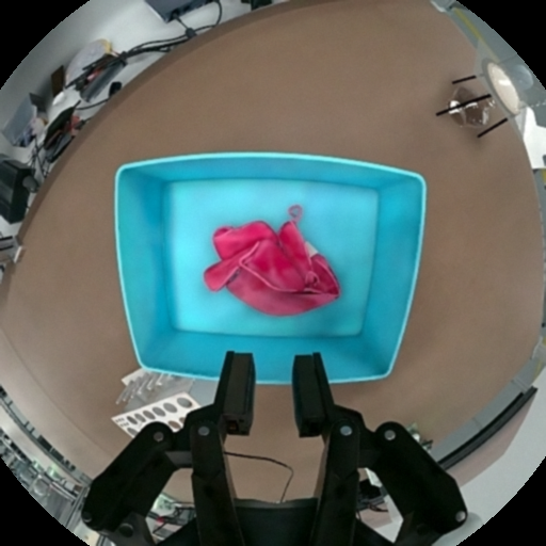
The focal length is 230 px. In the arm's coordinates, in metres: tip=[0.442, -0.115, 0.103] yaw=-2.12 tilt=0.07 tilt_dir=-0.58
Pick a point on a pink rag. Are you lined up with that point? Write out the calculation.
Pink rag: at (276, 282)
Going straight down, the gripper lands at: (273, 286)
Offset right in the picture ≈ 0.004 m
Offset up in the picture ≈ 0.006 m
Picture right, in the arm's axes = (cos(yaw), sin(yaw)) = (cos(-2.12), sin(-2.12)) = (-0.522, -0.853)
Picture up, in the arm's axes = (-sin(yaw), cos(yaw)) = (0.853, -0.522)
Move = offset right × picture right + offset up × picture up = 0.004 × (-0.522, -0.853) + 0.006 × (0.853, -0.522) = (0.003, -0.007) m
Target = tip + move = (0.442, -0.115) + (0.003, -0.007) = (0.445, -0.122) m
Distance to move = √(0.003² + (-0.007)²) = 0.008 m
Lined up (within 0.02 m)? 0.008 < 0.02, so yes
